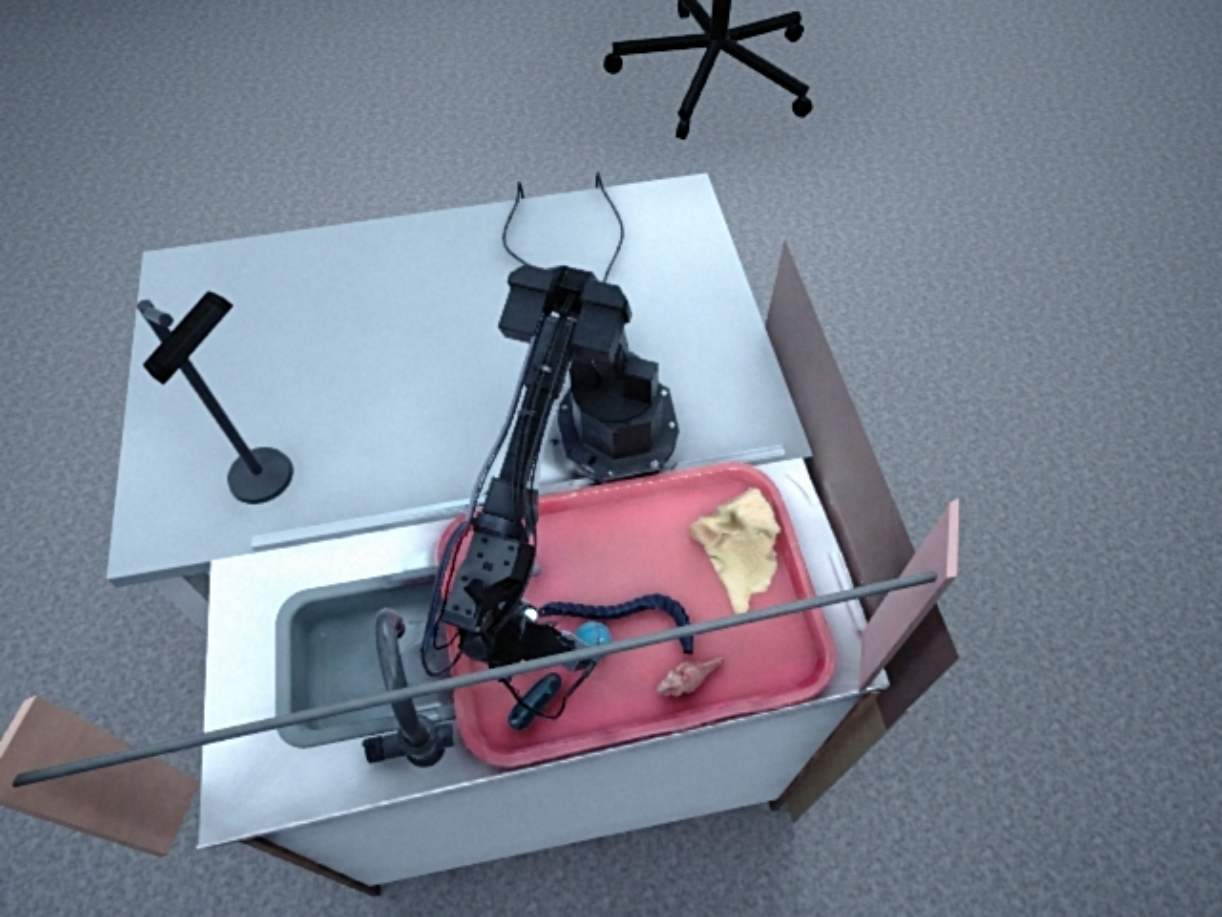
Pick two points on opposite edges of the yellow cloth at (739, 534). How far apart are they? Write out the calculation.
Physical size ≈ 10.6 cm
Edges: (722, 504), (769, 584)
Apparent size = √((769 - 722)² + (584 - 504)²) = 93 px
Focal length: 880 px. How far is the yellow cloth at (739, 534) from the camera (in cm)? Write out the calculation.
Depth = focal length · physical size / apparent size = 880 · 10.6 / 93 = 100.3 cm
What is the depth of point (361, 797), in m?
0.891
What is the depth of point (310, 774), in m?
0.903
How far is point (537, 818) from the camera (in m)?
1.234
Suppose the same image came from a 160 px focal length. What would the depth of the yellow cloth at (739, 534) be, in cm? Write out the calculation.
Depth = focal length · physical size / apparent size = 160 · 10.6 / 93 = 18.2 cm
